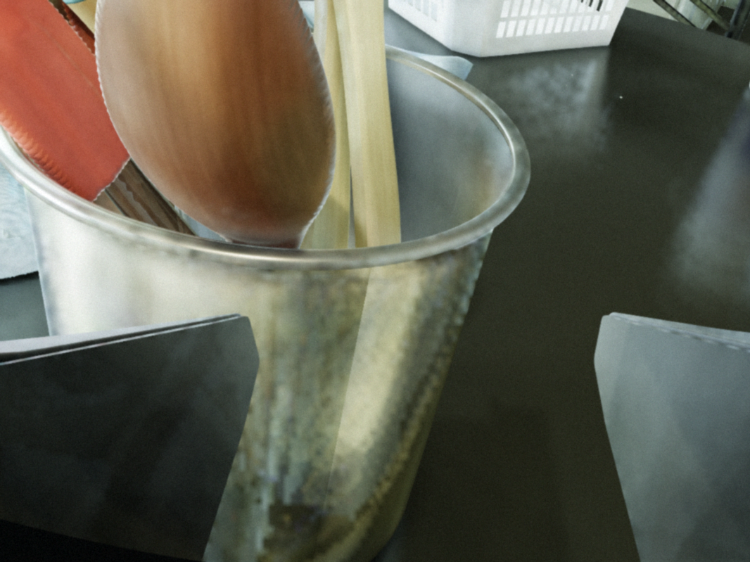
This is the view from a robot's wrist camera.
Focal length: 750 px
If I wanted my jaws lined up with the spot at pixel x=252, y=151, how far would I slide sideways (centimeters)? A rough figure will do. Say it as you would aloud. left by three centimetres
How far is it from the fingertips to the spot at pixel x=387, y=337 (centimeters)? A rough figure will do. Say it as you would aloud. seven centimetres
sideways move needed to align with the spot at pixel x=330, y=55 (centimeters)? A rough figure will do. Say it as you would aloud. left by four centimetres
What distance separates the spot at pixel x=330, y=55 from the camera (centimeters)? A rough figure will do. Say it as you would aloud. twenty-five centimetres
